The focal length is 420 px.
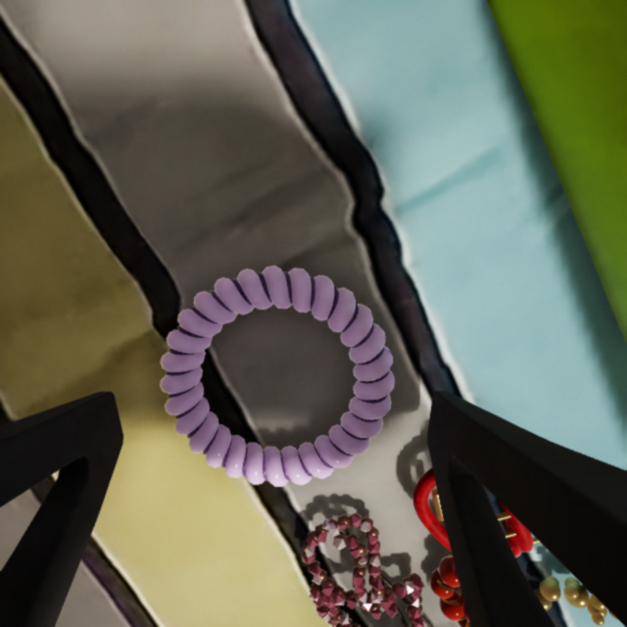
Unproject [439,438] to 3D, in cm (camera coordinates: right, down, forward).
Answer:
(2.7, 2.7, 9.0)

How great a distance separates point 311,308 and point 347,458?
0.04 metres

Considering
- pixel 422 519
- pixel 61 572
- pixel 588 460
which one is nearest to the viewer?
pixel 588 460

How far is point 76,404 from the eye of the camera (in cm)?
8.2

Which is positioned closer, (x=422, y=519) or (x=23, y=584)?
(x=23, y=584)

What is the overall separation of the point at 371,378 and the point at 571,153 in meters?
0.06

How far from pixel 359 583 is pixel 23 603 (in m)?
0.07

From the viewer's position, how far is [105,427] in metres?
0.09

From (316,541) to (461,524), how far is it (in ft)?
0.15

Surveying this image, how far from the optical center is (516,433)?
6.5cm

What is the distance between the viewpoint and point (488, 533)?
0.08 metres

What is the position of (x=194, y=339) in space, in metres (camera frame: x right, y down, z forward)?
(-0.026, 0.006, 0.094)

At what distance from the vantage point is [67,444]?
0.251 feet

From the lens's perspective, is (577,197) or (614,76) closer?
(614,76)

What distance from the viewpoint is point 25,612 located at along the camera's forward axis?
68 mm

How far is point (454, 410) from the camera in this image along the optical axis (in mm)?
80

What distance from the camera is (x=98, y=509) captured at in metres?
0.09

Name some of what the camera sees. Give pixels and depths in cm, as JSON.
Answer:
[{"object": "purple spiral hair tie", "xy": [347, 439], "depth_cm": 10.0}, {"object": "pink beaded hair accessory", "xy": [318, 592], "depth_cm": 11.4}]
